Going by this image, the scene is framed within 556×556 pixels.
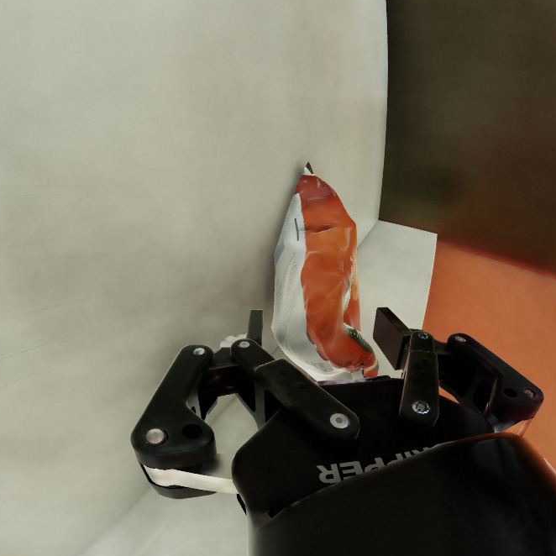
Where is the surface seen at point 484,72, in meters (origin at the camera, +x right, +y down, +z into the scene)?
(0.290, -0.288, 0.248)

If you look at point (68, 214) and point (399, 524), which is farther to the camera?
point (68, 214)

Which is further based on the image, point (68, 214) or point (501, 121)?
point (501, 121)

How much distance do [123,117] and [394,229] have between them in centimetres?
42.1

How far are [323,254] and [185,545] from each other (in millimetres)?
170

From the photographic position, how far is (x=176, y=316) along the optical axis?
11.9 centimetres

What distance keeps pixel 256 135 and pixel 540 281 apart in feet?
1.512

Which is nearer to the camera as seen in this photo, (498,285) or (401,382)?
(401,382)

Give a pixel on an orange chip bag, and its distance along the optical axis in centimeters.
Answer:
[331, 334], 10.7 centimeters

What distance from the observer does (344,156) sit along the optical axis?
24.5cm

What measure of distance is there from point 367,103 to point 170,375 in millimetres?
326

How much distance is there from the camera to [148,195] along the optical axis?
90mm

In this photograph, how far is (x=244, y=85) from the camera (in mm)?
111

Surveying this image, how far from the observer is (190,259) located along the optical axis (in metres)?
0.117

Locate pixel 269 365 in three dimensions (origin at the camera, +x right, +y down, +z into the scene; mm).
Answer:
(-3, 30, 94)

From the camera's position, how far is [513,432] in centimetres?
6.8

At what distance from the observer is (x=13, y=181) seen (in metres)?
0.048

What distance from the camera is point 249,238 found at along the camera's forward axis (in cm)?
15.2
